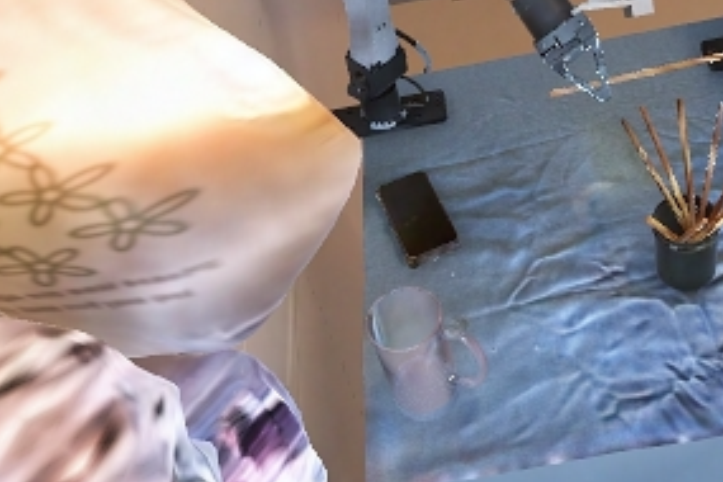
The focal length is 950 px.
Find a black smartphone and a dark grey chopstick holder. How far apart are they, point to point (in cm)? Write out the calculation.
Black smartphone: at (429, 221), depth ≈ 133.1 cm
Dark grey chopstick holder: at (696, 257), depth ≈ 114.7 cm
Difference in the image plane ≈ 33.4 cm
Depth difference = 133.1 − 114.7 = 18.4 cm
Total distance = √(difference in the image plane² + depth difference²) = √(33.4² + 18.4²) = 38.1 cm
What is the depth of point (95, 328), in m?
0.597
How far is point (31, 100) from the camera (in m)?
0.506
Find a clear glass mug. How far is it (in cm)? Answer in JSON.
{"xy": [404, 328], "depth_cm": 112.6}
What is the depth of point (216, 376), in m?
0.636
